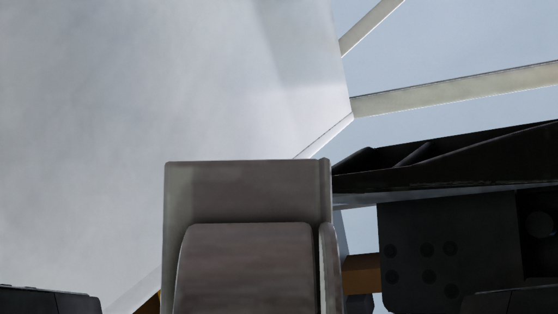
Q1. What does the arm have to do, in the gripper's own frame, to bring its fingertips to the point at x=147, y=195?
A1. left 2.7 inches / down 4.0 inches / forward 7.8 inches

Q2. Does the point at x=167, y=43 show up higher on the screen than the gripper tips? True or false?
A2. true

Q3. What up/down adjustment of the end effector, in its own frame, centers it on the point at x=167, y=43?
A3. down 1.7 inches

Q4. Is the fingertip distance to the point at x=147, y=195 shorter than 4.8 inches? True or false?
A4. false

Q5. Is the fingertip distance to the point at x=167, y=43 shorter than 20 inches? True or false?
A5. true

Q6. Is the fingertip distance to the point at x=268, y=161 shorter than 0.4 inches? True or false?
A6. false

